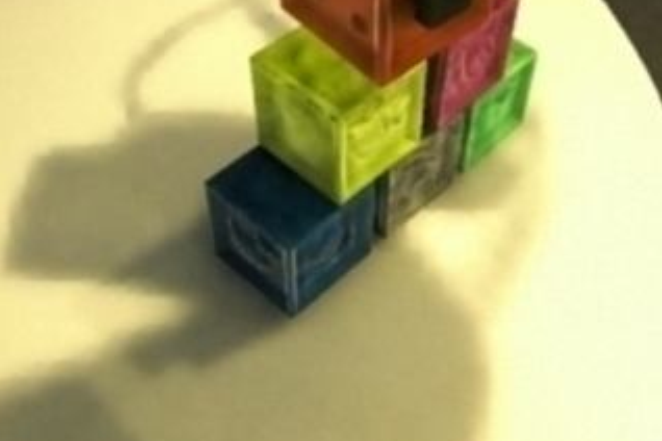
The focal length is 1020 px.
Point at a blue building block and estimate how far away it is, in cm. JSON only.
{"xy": [311, 246], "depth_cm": 45.0}
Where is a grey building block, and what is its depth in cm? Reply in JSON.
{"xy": [396, 184], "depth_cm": 48.7}
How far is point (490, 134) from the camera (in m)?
0.545
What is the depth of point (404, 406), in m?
0.443
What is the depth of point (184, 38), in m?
0.586
